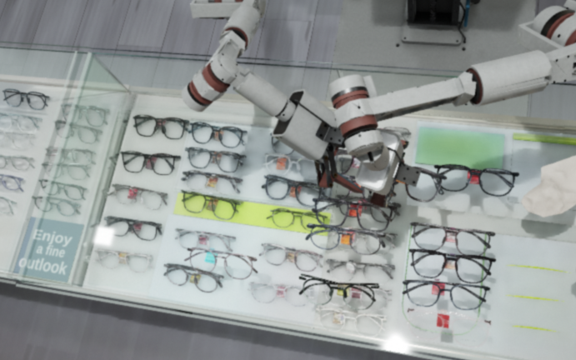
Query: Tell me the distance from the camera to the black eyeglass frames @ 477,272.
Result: The camera is separated from the black eyeglass frames @ 477,272 by 1057 mm.
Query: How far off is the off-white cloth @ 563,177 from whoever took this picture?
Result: From the lens, the off-white cloth @ 563,177 is about 1093 mm away.
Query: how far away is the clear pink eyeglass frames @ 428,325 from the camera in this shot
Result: Seen from the camera, the clear pink eyeglass frames @ 428,325 lie at a depth of 1043 mm.
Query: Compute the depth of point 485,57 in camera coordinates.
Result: Along the camera's viewing axis, point 485,57 is 1739 mm out.
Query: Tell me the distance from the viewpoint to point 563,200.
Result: The depth of point 563,200 is 1075 mm.
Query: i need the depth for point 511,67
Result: The image puts point 511,67 at a depth of 772 mm.
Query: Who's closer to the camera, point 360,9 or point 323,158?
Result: Looking at point 360,9 and point 323,158, what sits nearer the lens is point 323,158.
